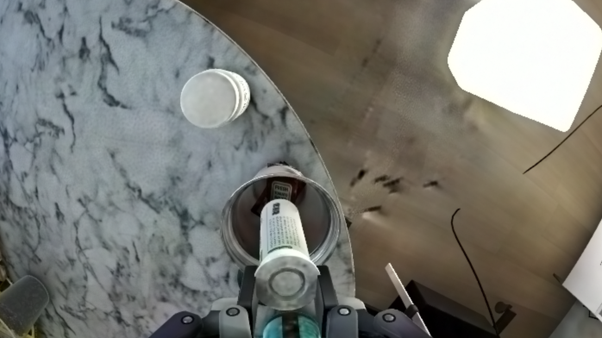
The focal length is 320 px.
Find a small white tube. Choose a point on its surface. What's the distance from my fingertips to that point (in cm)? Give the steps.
Where the fingertips would meet: at (286, 279), depth ≈ 17.4 cm
Small white tube: at (281, 212), depth ≈ 21.1 cm
Ahead = object depth - fingertip depth = 21.1 - 17.4 = 3.7 cm
Right of the fingertips ≈ -0.3 cm
Down from the fingertips ≈ -3.5 cm
Total distance = √(ahead² + right² + down²) = √(3.7² + (-0.3)² + (-3.5)²) = 5.1 cm
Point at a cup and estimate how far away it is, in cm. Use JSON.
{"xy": [21, 310], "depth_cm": 35.2}
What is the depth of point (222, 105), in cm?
24.6
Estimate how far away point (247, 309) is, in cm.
13.5
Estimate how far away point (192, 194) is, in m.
0.373
